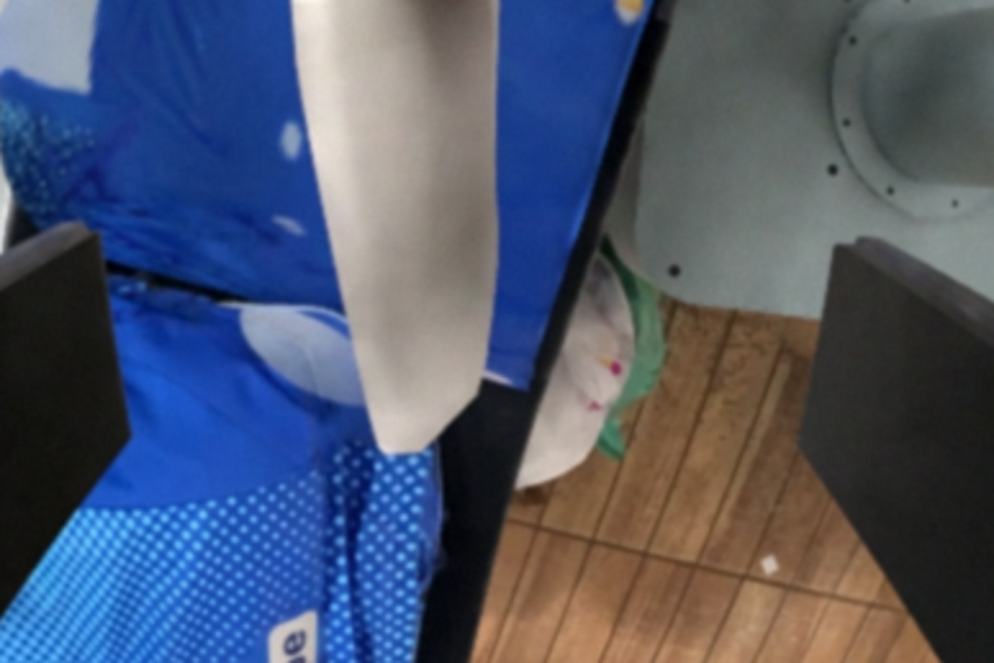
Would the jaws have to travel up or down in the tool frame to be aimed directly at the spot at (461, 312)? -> down
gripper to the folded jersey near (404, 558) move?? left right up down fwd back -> left by 3.4 centimetres, down by 17.2 centimetres, forward by 18.6 centimetres
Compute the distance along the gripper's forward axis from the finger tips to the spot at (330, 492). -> about 18.3 centimetres
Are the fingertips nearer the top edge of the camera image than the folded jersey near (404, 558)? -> yes
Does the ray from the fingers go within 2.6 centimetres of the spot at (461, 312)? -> yes
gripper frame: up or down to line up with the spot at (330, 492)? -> down
